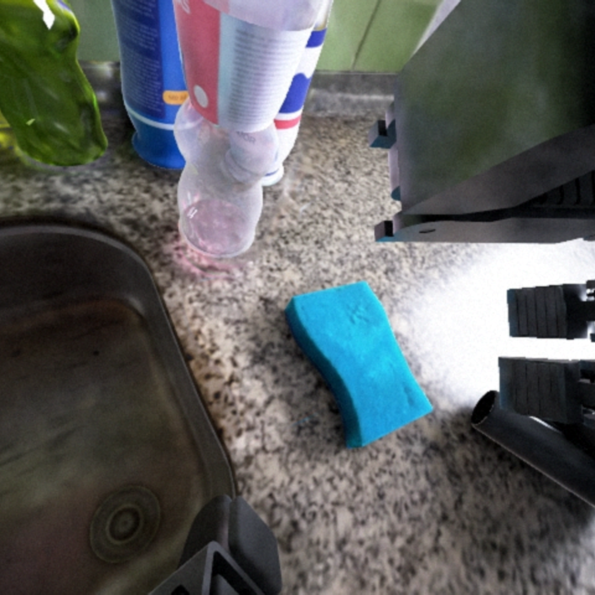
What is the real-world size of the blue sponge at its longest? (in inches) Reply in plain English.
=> The longest side of the blue sponge is approximately 4.4 inches.
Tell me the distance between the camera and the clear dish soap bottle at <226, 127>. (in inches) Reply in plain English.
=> The distance from the camera to the clear dish soap bottle at <226, 127> comes out to 6.3 inches.
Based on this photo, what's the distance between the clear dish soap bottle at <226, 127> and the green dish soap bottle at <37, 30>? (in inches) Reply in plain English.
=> distance from the clear dish soap bottle at <226, 127> to the green dish soap bottle at <37, 30> is roughly 5.1 inches
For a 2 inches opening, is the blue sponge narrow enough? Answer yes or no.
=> no
